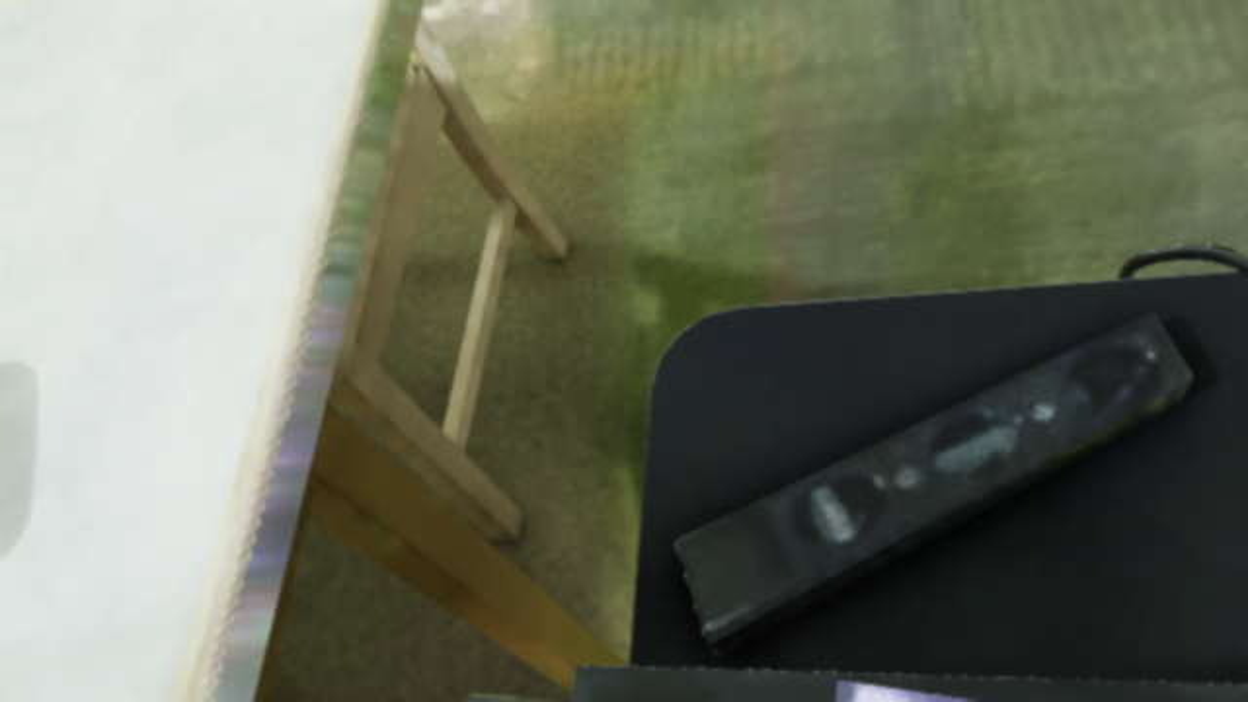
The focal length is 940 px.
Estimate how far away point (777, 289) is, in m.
1.241
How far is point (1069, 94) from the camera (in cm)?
127.6
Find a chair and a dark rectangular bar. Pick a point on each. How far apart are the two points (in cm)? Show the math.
Chair: at (387, 244), depth ≈ 90.1 cm
Dark rectangular bar: at (841, 527), depth ≈ 30.4 cm
Difference across the image ≈ 33.7 cm
Depth difference = 90.1 − 30.4 = 59.7 cm
Distance = √(difference across the image² + depth difference²) = √(33.7² + 59.7²) = 68.6 cm
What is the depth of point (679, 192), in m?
1.370
